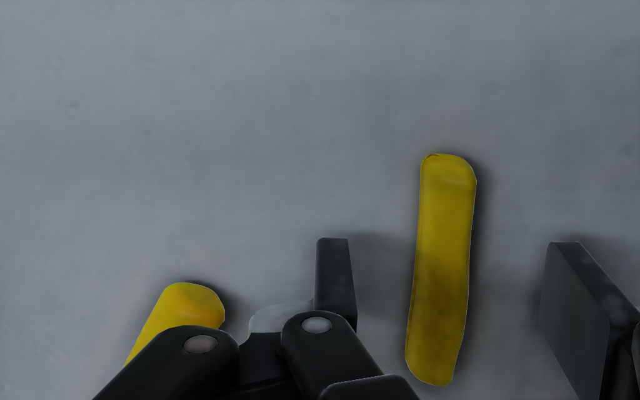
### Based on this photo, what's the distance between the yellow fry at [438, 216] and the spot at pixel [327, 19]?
approximately 4.9 centimeters

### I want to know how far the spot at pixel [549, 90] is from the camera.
approximately 16.5 centimeters

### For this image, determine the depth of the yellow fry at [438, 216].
approximately 16.7 centimeters

